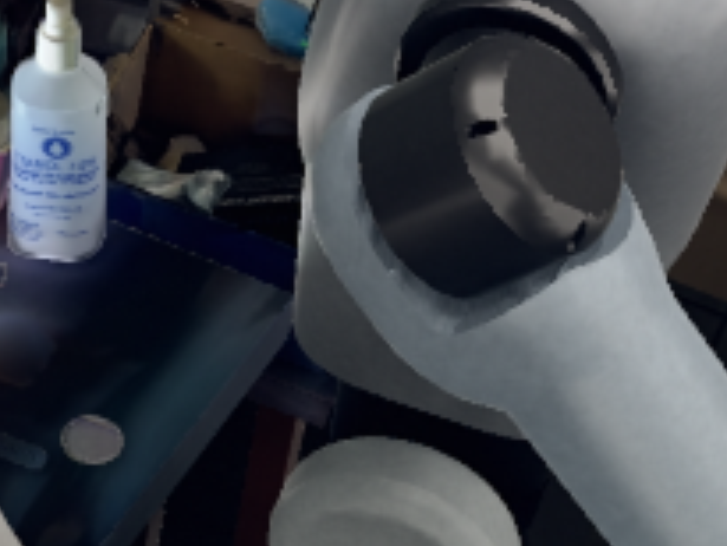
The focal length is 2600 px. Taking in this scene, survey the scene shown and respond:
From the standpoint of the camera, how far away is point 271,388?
210.1cm

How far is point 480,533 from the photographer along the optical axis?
4.657 ft

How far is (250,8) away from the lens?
7.522ft

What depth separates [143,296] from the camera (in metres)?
1.940

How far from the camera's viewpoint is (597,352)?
111.5 cm

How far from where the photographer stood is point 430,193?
1090 millimetres

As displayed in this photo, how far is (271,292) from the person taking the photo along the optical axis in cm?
196.3

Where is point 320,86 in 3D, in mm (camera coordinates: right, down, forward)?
(-21, -92, 1287)

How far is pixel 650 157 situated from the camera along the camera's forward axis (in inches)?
48.14

